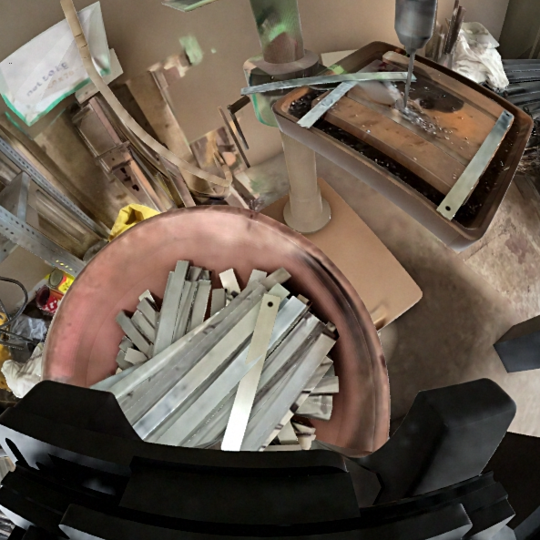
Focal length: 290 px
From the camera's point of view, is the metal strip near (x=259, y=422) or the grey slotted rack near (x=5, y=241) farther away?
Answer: The grey slotted rack
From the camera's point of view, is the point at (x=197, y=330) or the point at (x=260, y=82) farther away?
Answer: The point at (x=260, y=82)
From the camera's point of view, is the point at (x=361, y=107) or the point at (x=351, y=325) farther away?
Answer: The point at (x=361, y=107)
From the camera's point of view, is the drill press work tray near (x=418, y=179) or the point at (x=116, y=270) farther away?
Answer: The point at (x=116, y=270)
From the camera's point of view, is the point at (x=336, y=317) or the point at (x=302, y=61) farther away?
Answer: The point at (x=302, y=61)
